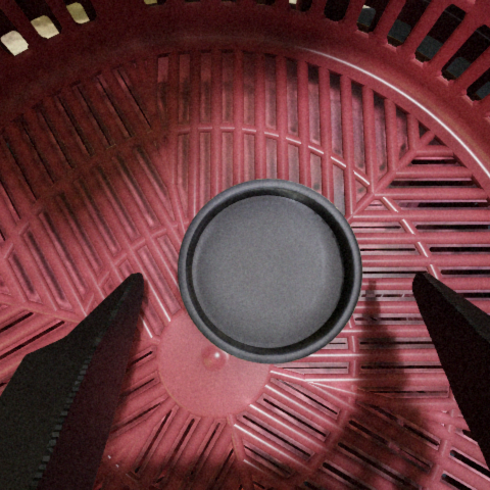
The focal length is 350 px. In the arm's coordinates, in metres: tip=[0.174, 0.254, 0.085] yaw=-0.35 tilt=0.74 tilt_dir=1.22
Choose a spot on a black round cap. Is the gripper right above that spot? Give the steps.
Black round cap: at (306, 276)
Going straight down, the gripper lands at: (274, 272)
Error right in the image ≈ 0.010 m
Error up in the image ≈ -0.002 m
Image right, in the arm's axes = (cos(yaw), sin(yaw)) = (cos(-0.35), sin(-0.35)) = (0.939, -0.343)
Image up, in the arm's axes = (-sin(yaw), cos(yaw)) = (0.343, 0.939)
Move = error right * image right + error up * image up = 0.010 * (0.939, -0.343) + (-0.002) * (0.343, 0.939) = (0.009, -0.005) m
Goal = tip + move = (0.174, 0.254) + (0.009, -0.005) = (0.183, 0.249) m
Length of the move = sqrt(0.009^2 + (-0.005)^2) = 0.010 m
Lined up (within 0.02 m)? 0.010 < 0.02, so yes
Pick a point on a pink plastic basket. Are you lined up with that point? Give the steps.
Pink plastic basket: at (323, 103)
Going straight down, the gripper lands at: (274, 272)
Error right in the image ≈ 0.020 m
Error up in the image ≈ 0.064 m
Image right, in the arm's axes = (cos(yaw), sin(yaw)) = (cos(-0.35), sin(-0.35)) = (0.939, -0.343)
Image up, in the arm's axes = (-sin(yaw), cos(yaw)) = (0.343, 0.939)
Move = error right * image right + error up * image up = 0.020 * (0.939, -0.343) + 0.064 * (0.343, 0.939) = (0.041, 0.053) m
Goal = tip + move = (0.174, 0.254) + (0.041, 0.053) = (0.215, 0.307) m
Length of the move = sqrt(0.041^2 + 0.053^2) = 0.067 m
Lined up (within 0.02 m)? 0.067 >= 0.02, so no
